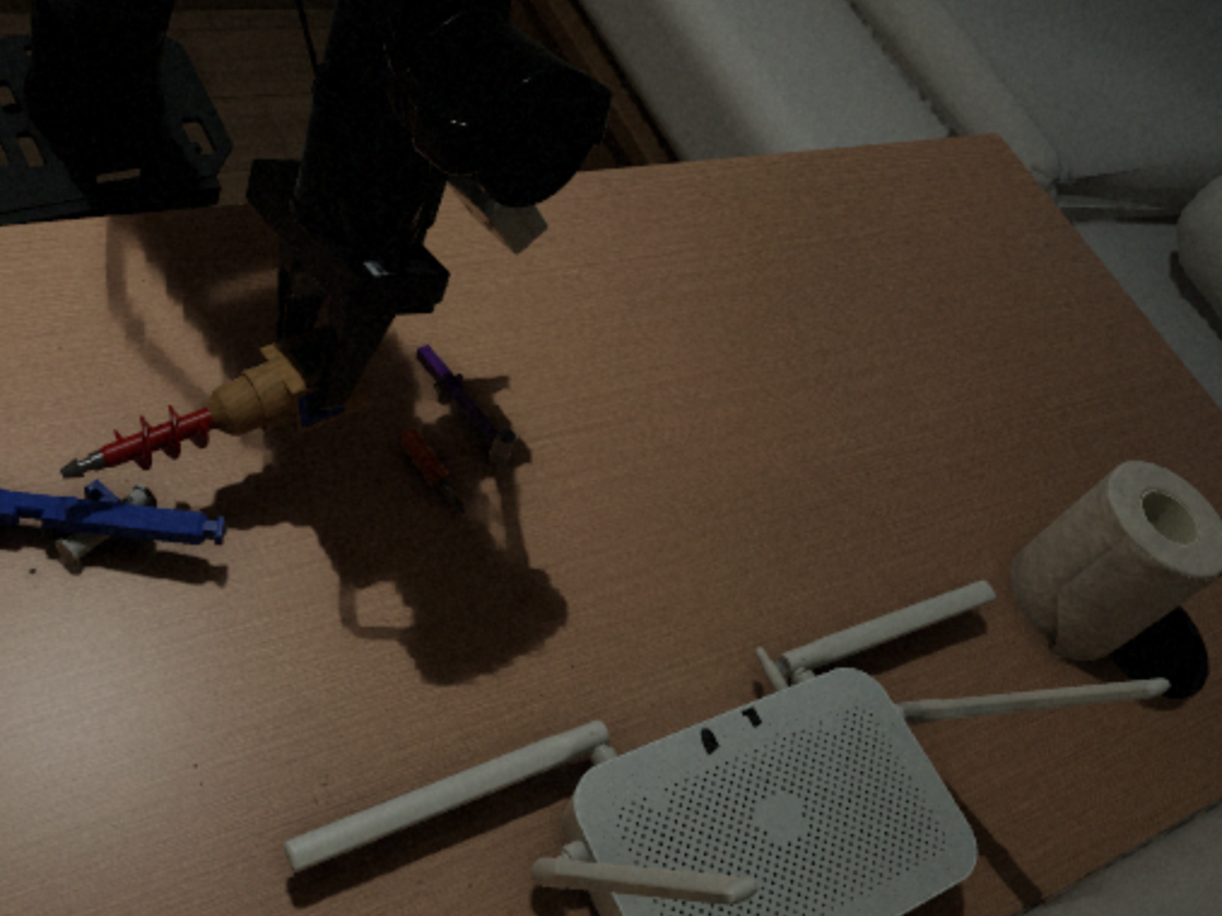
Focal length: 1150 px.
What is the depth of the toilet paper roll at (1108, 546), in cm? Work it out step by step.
Actual span ≈ 8.2 cm
Opposite edges: (1077, 501), (1159, 619)
Apparent span = sqrt((1159 - 1077)^2 + (619 - 501)^2) = 144 px
Distance from the camera = focal length * actual span / apparent span = 1150 * 8.2 / 144 = 65.5 cm
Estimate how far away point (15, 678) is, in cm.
51.9
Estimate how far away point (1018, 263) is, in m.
0.928
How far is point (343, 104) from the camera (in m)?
0.465
